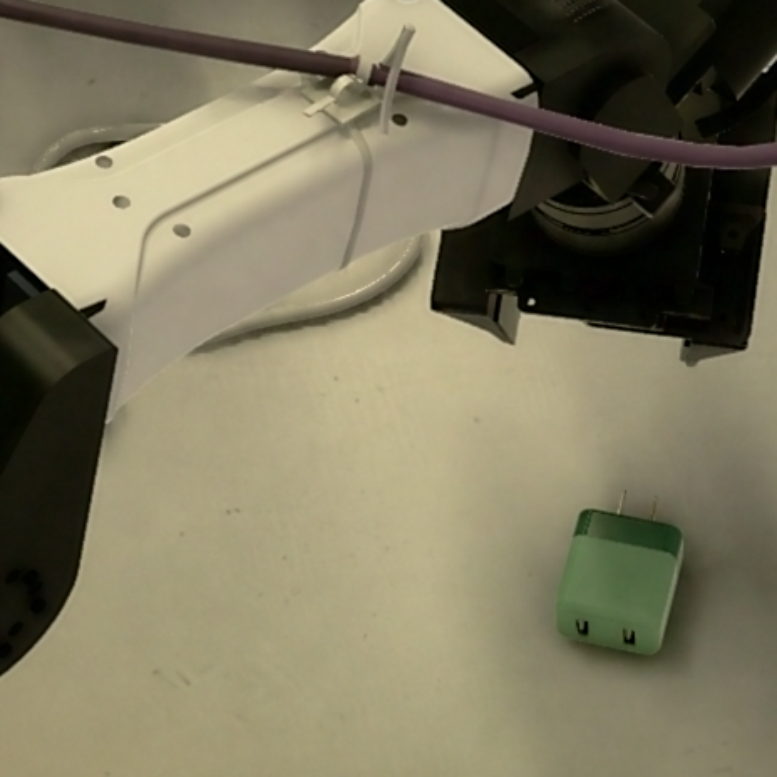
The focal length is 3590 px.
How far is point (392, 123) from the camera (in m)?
1.042
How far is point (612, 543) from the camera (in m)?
1.373
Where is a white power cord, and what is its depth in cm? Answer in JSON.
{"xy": [262, 320], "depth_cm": 146.1}
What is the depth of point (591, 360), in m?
1.451
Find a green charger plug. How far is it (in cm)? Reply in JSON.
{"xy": [602, 571], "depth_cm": 136.6}
